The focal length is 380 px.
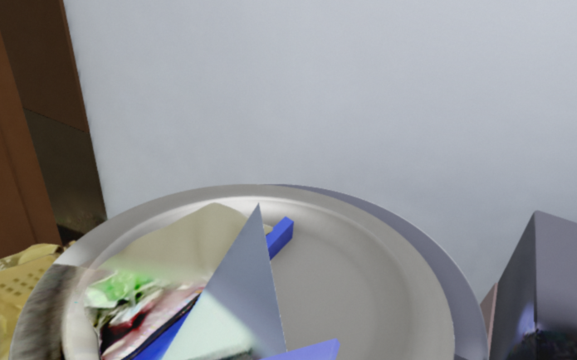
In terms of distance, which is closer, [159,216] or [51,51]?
[159,216]

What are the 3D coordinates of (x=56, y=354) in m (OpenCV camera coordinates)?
(-0.108, 0.083, 0.192)

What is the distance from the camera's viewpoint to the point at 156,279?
0.748 feet

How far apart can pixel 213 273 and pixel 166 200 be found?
102 mm

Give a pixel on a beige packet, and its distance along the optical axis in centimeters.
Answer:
(183, 271), 23.5 centimeters

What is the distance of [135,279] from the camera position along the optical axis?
0.23m

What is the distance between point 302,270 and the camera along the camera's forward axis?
0.886 ft

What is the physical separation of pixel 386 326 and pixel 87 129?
1.881ft

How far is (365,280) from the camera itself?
0.27 m

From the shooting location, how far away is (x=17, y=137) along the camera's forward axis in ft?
2.47

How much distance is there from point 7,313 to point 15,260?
17.6 cm

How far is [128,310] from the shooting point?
214 millimetres

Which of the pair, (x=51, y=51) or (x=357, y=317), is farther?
(x=51, y=51)

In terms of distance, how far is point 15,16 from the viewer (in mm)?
608

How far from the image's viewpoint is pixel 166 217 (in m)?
0.29

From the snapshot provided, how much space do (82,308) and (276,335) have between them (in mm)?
131

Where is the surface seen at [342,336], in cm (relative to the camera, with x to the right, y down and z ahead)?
(3.3, 9.5, 22.2)

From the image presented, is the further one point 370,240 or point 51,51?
point 51,51
